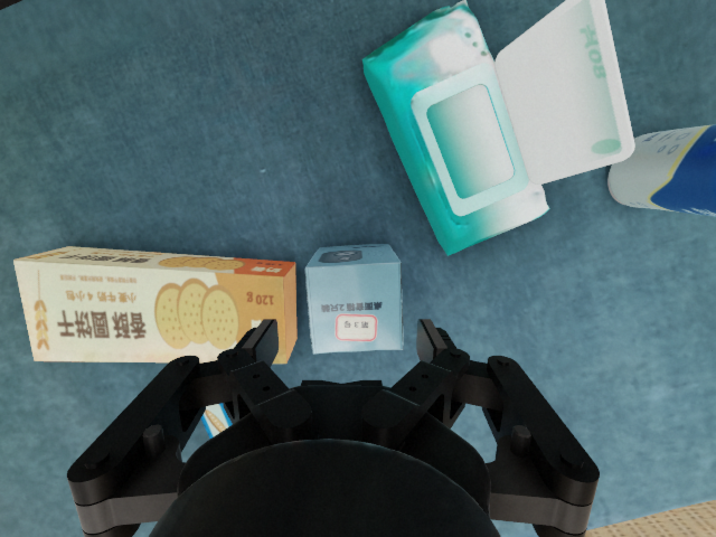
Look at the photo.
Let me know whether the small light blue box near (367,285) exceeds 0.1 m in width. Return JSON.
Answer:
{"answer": false}
